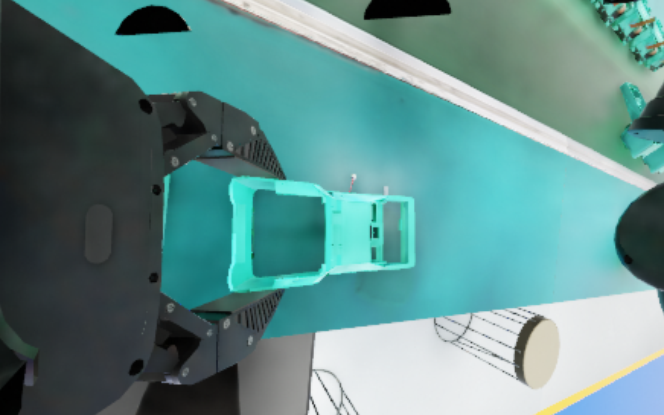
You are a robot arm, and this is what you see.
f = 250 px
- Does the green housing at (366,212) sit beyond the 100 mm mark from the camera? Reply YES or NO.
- YES
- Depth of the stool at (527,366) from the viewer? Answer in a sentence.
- Measured from the camera, the stool at (527,366) is 887 mm away.
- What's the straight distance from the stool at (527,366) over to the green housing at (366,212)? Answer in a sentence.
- The real-world distance between the stool at (527,366) and the green housing at (366,212) is approximately 1193 mm.
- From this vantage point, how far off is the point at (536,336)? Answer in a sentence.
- From the viewpoint of this photo, the point at (536,336) is 914 mm away.
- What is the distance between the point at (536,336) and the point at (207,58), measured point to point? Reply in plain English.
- Straight-line distance, the point at (536,336) to the point at (207,58): 1355 mm.
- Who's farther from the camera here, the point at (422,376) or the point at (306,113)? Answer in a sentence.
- Between the point at (306,113) and the point at (422,376), the one that lies farther from the camera is the point at (422,376).
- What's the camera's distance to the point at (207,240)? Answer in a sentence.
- From the lens, the point at (207,240) is about 227 mm away.
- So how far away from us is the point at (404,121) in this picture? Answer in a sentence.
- The point at (404,121) has a depth from the camera of 308 mm.
